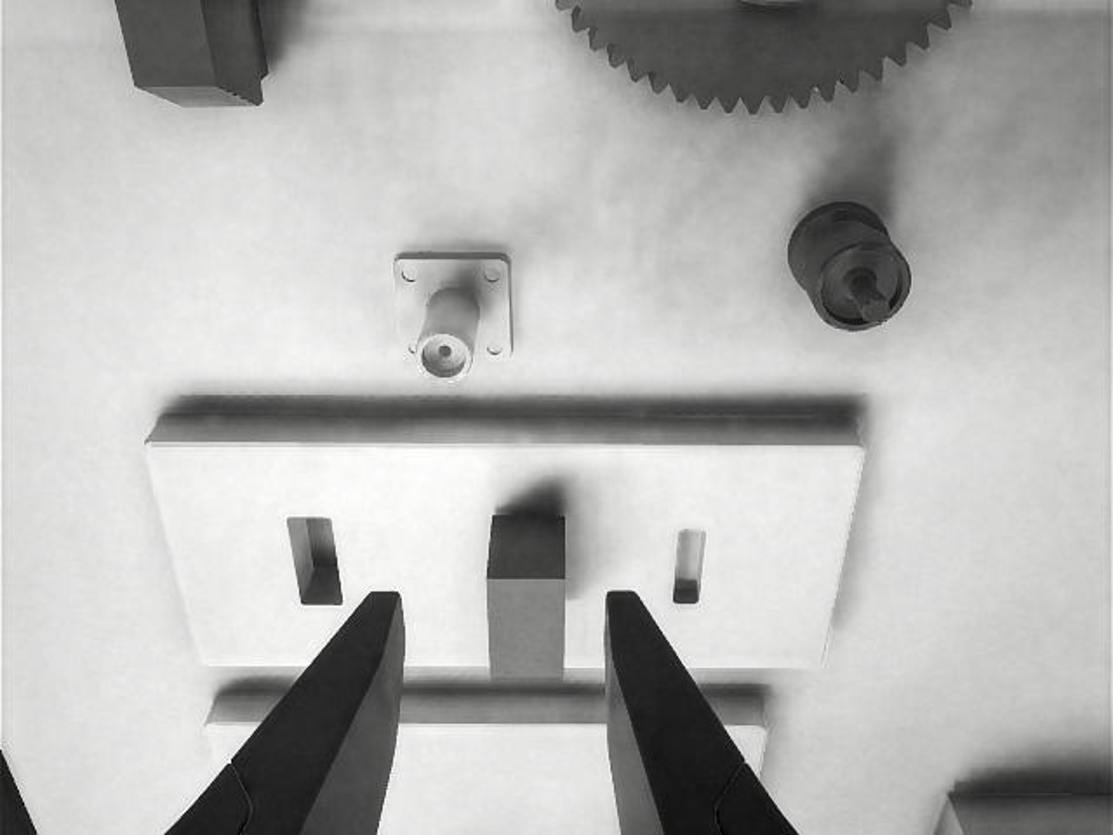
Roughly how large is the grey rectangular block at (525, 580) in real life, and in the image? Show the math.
Actual size ≈ 2.6 cm
Endpoints: (525, 515), (525, 676)
Size in the image = 676 - 515 = 161 px
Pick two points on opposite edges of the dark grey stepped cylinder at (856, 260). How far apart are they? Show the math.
Actual size ≈ 1.3 cm
Endpoints: (807, 294), (890, 239)
Size in the image = sqrt((890 - 807)^2 + (294 - 239)^2) = 100 px
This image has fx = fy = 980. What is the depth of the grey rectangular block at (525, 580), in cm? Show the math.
Depth = focal length * actual size / size in the image = 980 * 2.6 / 161 = 15.8 cm
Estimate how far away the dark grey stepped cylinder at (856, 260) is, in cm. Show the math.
Depth = focal length * actual size / size in the image = 980 * 1.3 / 100 = 12.7 cm
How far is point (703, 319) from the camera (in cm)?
15.4
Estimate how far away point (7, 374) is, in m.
0.160
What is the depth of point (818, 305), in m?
0.136
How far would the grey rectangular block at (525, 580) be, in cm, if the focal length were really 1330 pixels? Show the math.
Depth = focal length * actual size / size in the image = 1330 * 2.6 / 161 = 21.5 cm
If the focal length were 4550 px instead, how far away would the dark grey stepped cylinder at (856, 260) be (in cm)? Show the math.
Depth = focal length * actual size / size in the image = 4550 * 1.3 / 100 = 59.1 cm
